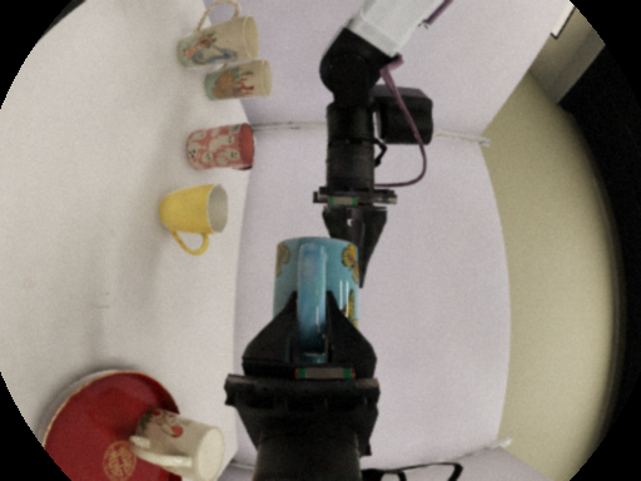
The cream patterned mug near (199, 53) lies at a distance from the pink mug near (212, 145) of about 18.1 cm.
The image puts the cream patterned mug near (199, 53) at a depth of 28.9 cm.
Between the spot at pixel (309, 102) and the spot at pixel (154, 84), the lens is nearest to the spot at pixel (154, 84).
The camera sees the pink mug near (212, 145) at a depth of 38.0 cm.
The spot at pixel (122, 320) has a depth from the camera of 23.3 cm.
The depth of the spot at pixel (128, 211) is 25.6 cm.
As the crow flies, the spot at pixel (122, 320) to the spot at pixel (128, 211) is 15.1 cm.
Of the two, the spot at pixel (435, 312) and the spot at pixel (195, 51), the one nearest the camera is the spot at pixel (195, 51).
